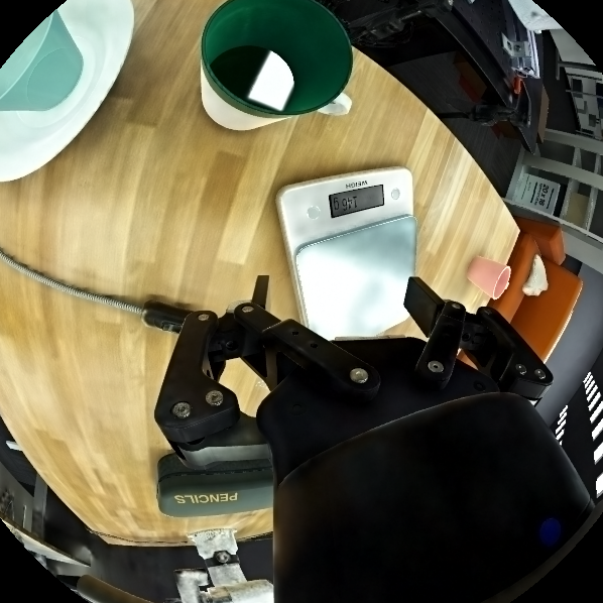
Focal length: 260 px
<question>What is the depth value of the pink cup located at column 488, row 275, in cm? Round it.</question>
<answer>35 centimeters.</answer>
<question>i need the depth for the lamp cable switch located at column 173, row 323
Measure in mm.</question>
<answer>206 millimeters.</answer>
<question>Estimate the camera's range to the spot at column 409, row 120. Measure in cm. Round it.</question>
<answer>22 centimeters.</answer>
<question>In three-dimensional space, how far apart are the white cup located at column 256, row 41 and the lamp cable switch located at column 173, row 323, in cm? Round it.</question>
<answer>23 centimeters.</answer>
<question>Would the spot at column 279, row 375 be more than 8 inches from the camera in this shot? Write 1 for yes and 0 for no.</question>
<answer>0</answer>
